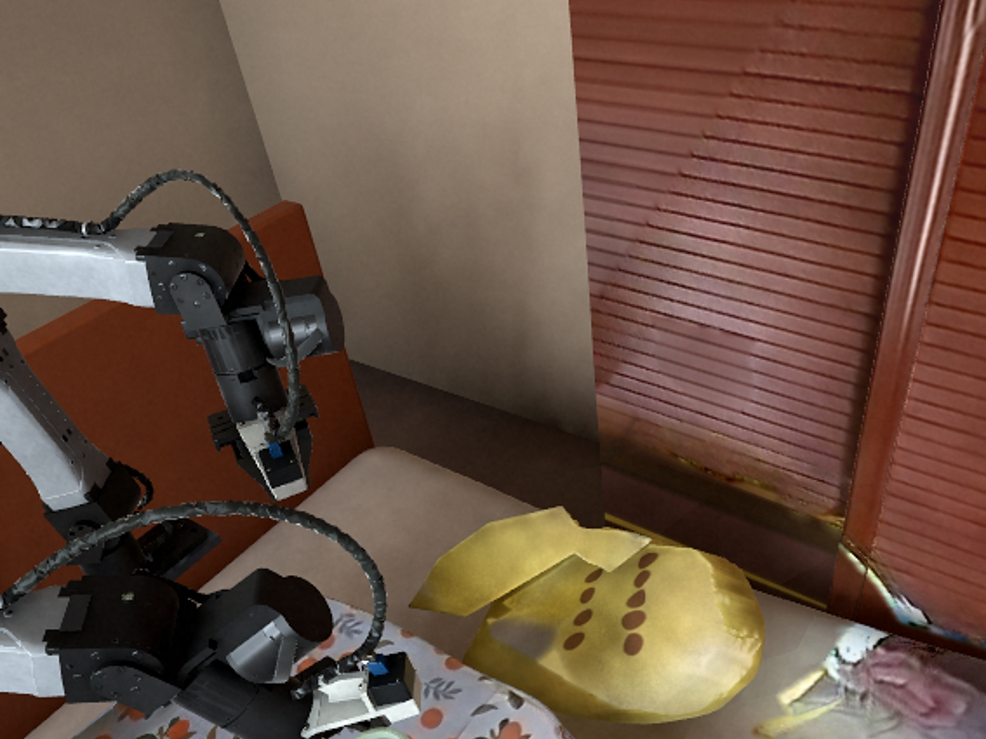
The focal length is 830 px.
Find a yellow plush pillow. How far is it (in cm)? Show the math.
Location: (658, 656)
Opposite edges: (431, 568), (757, 672)
Span in the image = sqrt((757 - 431)^2 + (672 - 568)^2) = 342 px
Real span ≈ 41.1 cm
Distance = focal length * real span / span in the image = 830 * 41.1 / 342 = 99.7 cm
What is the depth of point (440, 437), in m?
2.413
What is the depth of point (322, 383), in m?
1.523
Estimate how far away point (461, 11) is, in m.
1.785
